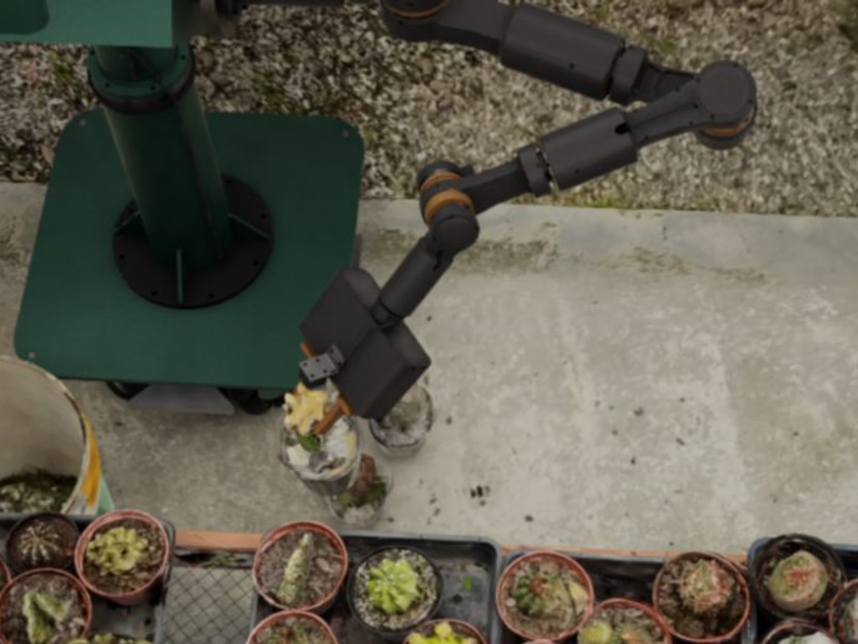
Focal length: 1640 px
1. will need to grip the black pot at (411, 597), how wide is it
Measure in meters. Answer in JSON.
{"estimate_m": 0.10}
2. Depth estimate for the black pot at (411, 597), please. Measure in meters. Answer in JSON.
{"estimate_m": 1.69}
